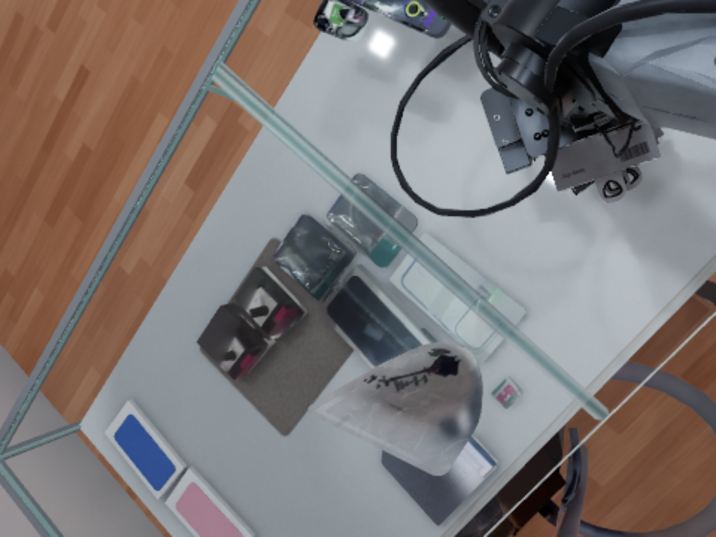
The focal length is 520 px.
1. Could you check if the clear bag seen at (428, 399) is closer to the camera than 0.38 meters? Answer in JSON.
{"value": false}
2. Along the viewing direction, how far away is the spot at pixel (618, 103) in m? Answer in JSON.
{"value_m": 0.207}
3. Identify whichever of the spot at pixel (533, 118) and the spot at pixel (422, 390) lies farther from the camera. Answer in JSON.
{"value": "spot at pixel (422, 390)"}
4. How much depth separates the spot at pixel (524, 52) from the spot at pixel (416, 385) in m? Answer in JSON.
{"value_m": 0.355}
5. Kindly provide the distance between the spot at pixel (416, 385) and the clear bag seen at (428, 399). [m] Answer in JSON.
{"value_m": 0.019}
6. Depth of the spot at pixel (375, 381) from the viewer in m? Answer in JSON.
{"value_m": 0.591}
